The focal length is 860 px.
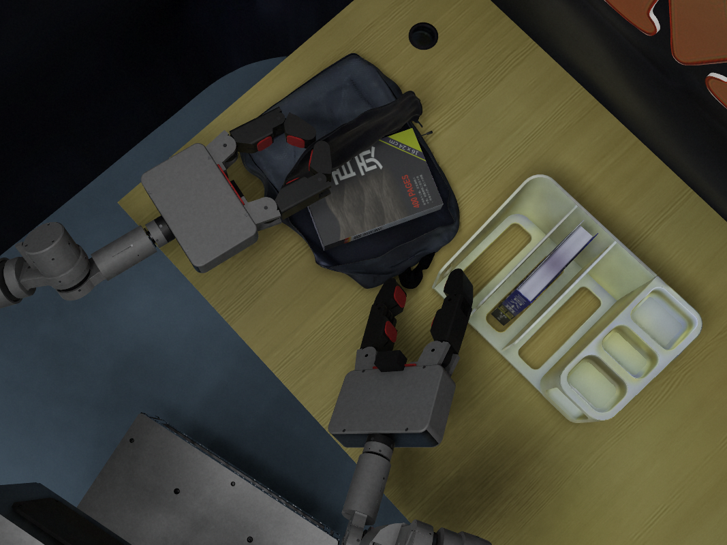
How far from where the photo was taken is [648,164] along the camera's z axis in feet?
5.459

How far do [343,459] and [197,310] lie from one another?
1.847 feet

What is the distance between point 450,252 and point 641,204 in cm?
37.7

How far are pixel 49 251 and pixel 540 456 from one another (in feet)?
2.972

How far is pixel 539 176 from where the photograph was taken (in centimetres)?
145.2

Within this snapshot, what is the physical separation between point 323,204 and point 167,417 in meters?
0.956

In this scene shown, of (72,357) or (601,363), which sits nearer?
(601,363)

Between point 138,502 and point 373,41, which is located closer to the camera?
point 373,41

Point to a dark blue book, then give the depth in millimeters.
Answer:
(529,291), 1368 millimeters

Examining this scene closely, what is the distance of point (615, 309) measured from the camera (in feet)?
4.943

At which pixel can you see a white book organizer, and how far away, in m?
(531, 208), 1.585 m

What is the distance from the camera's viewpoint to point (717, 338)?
159.5 centimetres

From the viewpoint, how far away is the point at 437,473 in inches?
60.29

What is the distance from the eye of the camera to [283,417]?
7.462 ft

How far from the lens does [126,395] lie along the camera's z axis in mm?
2276

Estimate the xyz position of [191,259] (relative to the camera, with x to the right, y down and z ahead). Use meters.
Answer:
(-0.260, -0.020, 1.289)

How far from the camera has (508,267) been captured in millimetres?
1608

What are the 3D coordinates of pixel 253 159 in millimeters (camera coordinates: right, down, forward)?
(-204, -210, 1592)

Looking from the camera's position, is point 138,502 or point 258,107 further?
point 138,502
